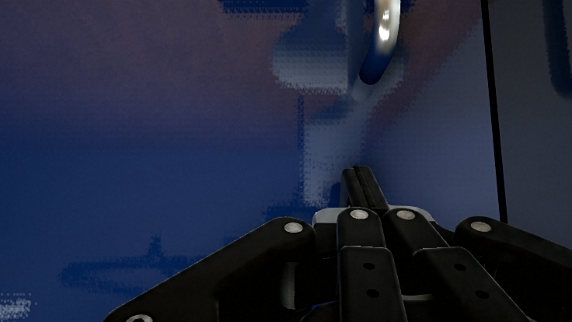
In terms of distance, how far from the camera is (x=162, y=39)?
19.5 centimetres

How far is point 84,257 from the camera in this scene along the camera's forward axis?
0.572 feet

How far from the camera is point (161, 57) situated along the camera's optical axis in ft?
0.63

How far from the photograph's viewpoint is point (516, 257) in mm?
112

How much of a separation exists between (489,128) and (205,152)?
11.6 centimetres

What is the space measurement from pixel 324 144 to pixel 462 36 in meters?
0.08

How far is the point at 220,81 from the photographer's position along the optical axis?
191 mm

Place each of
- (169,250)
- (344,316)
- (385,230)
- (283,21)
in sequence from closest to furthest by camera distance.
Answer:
(344,316) → (385,230) → (169,250) → (283,21)

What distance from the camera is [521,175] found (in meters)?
0.19

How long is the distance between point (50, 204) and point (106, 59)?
64 millimetres

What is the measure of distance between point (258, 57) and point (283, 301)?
0.356 feet

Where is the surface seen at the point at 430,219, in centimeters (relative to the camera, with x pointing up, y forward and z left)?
(-1.7, 13.6, -4.2)

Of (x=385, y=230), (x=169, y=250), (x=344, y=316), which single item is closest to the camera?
(x=344, y=316)

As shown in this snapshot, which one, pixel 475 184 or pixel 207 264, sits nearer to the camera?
pixel 207 264

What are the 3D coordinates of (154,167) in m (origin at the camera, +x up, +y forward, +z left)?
(-0.003, 0.183, 0.053)

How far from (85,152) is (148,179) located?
28 millimetres

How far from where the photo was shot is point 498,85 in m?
0.19

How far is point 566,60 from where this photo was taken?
7.75 inches

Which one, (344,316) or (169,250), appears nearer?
(344,316)

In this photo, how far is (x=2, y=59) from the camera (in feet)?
0.63

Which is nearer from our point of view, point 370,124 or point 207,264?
point 207,264

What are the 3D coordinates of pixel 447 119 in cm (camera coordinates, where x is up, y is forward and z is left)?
(1.7, 19.0, -6.6)

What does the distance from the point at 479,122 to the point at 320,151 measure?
0.07m
